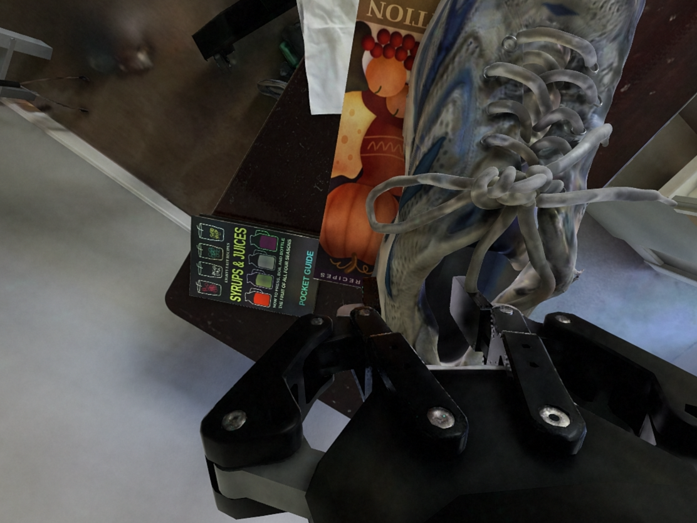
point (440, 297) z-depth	8.6 in
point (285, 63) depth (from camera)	44.0 in
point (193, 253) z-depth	20.7 in
